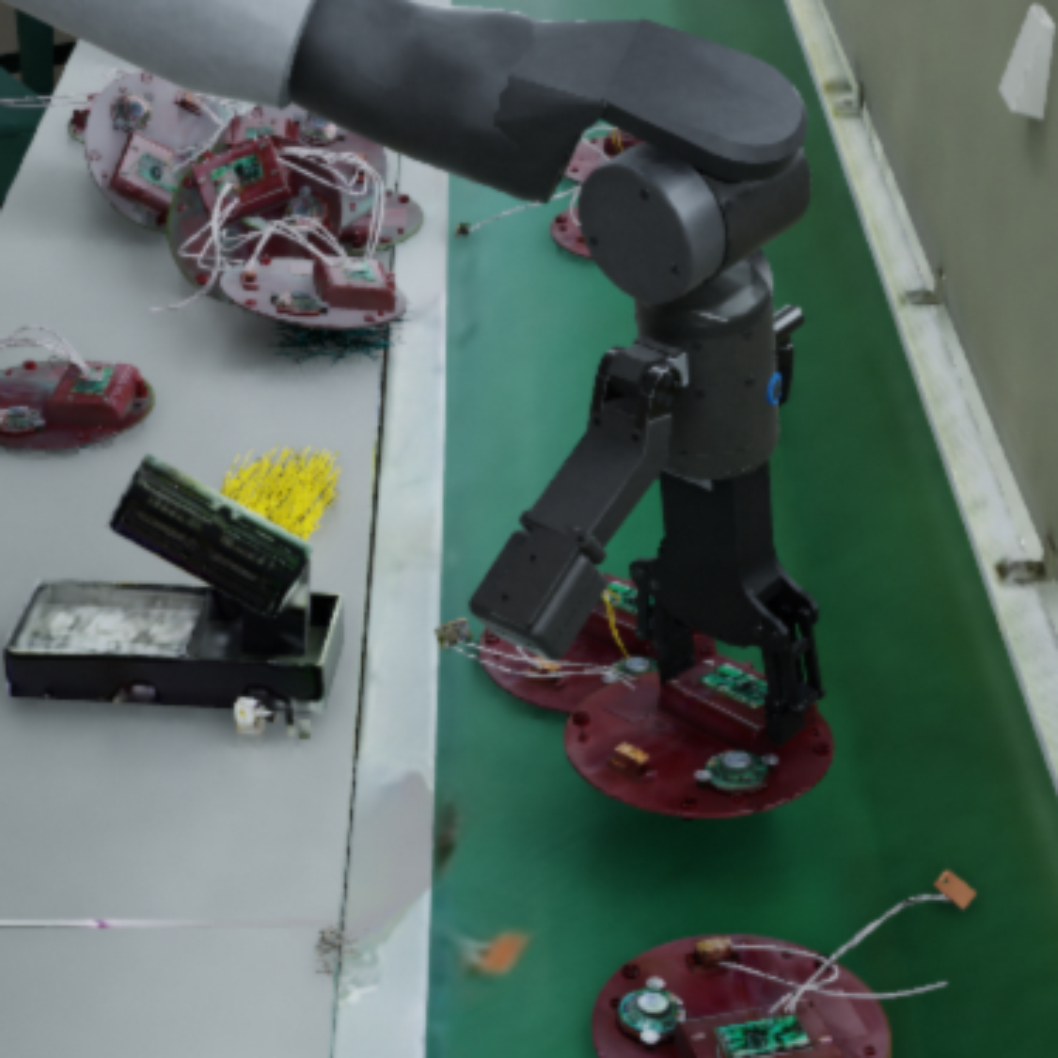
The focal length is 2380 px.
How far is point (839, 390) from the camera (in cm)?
154.8
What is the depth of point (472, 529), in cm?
138.7
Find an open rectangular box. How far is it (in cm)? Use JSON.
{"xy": [235, 554], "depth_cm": 119.0}
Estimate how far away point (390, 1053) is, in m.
0.995
